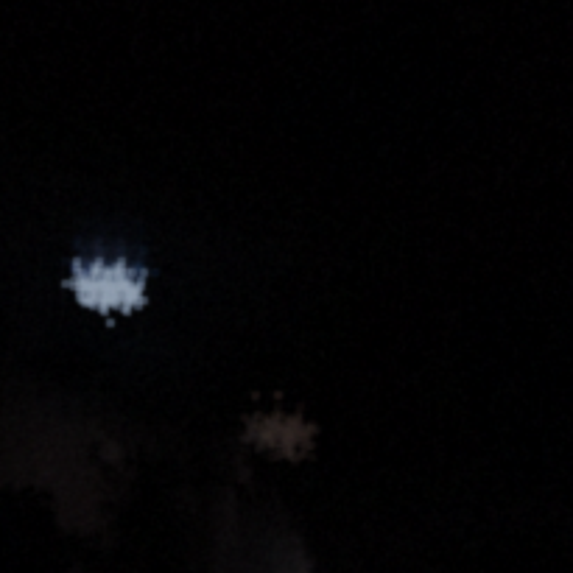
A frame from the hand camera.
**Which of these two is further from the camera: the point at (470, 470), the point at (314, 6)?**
the point at (470, 470)

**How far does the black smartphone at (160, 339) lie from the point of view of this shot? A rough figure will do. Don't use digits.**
twelve centimetres

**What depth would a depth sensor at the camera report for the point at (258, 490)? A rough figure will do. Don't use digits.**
fourteen centimetres

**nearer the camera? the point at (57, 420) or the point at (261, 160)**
the point at (261, 160)

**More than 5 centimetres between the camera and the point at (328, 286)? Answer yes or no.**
yes

